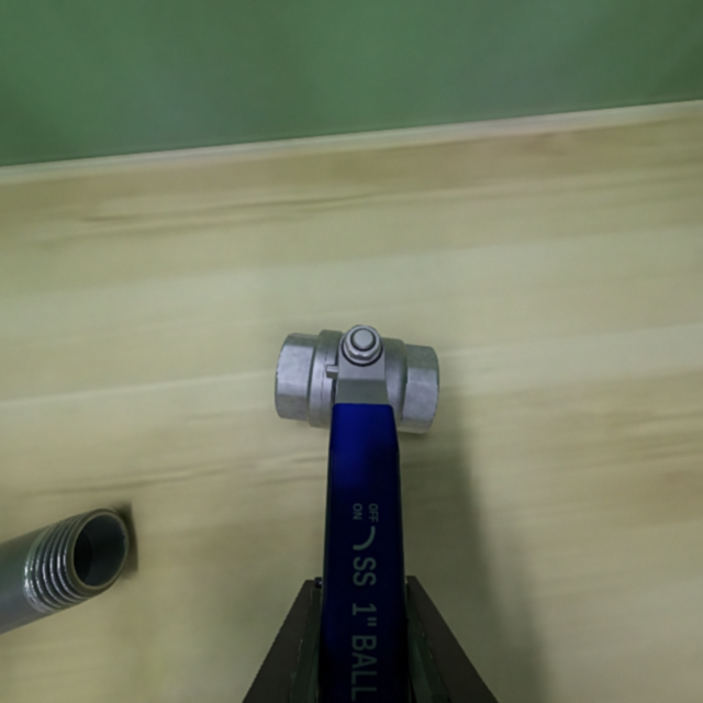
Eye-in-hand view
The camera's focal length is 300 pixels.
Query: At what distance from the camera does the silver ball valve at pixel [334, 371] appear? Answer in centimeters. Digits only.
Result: 10.3
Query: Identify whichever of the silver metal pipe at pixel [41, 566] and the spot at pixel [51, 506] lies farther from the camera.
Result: spot at pixel [51, 506]
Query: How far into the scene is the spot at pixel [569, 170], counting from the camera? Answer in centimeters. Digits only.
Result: 18.7
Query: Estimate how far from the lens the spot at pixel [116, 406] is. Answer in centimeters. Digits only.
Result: 15.0
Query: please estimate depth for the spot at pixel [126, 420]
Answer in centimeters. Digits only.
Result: 14.8
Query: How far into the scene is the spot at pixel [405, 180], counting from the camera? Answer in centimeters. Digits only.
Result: 18.6
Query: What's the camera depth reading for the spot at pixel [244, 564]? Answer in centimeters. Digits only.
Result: 13.1
